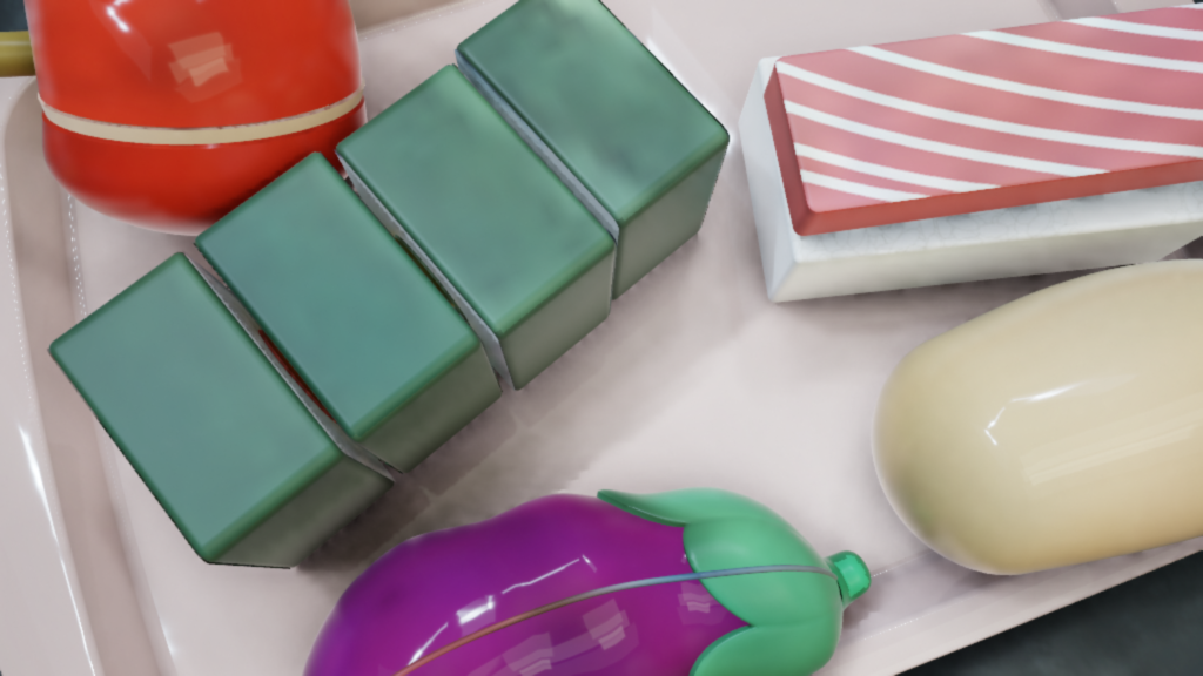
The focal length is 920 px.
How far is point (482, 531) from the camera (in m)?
0.13
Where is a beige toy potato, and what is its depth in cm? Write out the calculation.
Location: (1002, 440)
Edge pixels: (1026, 295), (1075, 564)
Size in pixels = sqrt((1075 - 1026)^2 + (564 - 295)^2) = 273 px
True size: about 3.8 cm
Depth = focal length * true size / size in pixels = 920 * 3.8 / 273 = 12.8 cm
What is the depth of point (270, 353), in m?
0.13
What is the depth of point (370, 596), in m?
0.12
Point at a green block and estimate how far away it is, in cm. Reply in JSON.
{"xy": [284, 266], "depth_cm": 12.3}
